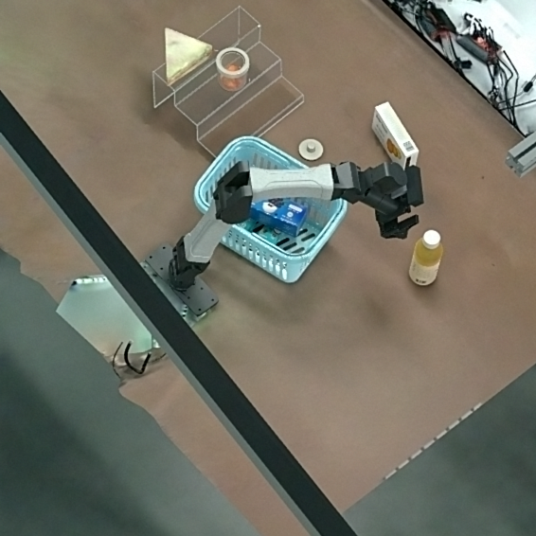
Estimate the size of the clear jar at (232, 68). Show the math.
Actual size ≈ 10.9 cm
Endpoints: (232, 47), (232, 92)
Size in pixels = 92 − 47 = 45 px
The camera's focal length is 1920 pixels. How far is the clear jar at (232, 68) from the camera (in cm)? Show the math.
Depth = focal length × actual size ÷ size in pixels = 1920 × 10.9 ÷ 45 = 465.1 cm
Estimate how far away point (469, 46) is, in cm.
490.4
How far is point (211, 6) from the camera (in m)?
4.91
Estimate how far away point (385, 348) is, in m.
4.53
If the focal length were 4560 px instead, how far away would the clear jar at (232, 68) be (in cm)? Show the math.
Depth = focal length × actual size ÷ size in pixels = 4560 × 10.9 ÷ 45 = 1104.5 cm
